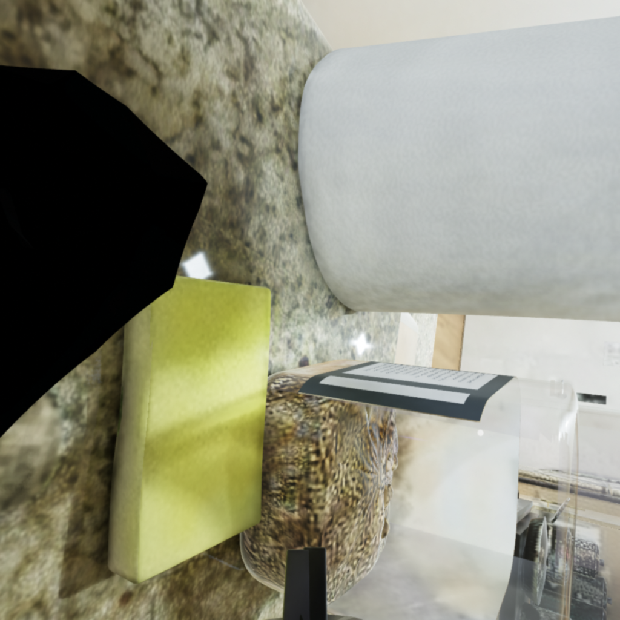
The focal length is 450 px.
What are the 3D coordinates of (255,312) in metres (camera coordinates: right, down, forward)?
(-0.026, 0.001, 0.214)

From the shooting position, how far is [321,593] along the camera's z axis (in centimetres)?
11.3

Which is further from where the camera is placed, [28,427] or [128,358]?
[128,358]

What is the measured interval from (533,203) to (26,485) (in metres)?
0.23

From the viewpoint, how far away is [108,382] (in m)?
0.17

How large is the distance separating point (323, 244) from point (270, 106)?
0.08m

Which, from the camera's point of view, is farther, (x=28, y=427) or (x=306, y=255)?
(x=306, y=255)

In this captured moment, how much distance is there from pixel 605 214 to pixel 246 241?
0.16m

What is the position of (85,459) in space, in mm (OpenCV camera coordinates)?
(-82, 54, 164)

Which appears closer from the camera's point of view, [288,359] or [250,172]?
[250,172]

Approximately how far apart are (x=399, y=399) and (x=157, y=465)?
10.4cm

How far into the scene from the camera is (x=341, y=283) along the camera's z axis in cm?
29.3

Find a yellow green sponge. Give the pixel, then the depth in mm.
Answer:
[172, 349], 175 mm

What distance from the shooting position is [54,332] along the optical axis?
0.054 feet

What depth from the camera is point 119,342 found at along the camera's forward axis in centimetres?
17.4

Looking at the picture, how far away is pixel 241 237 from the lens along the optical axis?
0.755 ft

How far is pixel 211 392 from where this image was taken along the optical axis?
19.1 cm

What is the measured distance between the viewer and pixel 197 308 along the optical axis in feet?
0.60
